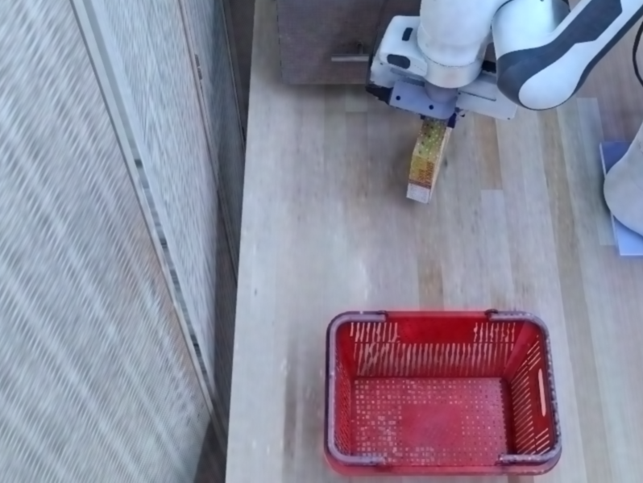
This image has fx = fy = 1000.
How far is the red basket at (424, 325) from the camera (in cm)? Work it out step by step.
Actual size ≈ 27.8 cm
Edge pixels: (324, 393), (555, 392)
Apparent size = sqrt((555 - 324)^2 + (393 - 392)^2) = 231 px
Depth = focal length * actual size / apparent size = 1000 * 27.8 / 231 = 120.3 cm
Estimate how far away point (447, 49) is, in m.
1.196
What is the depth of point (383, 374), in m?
1.338
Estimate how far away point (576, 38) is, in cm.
107.8
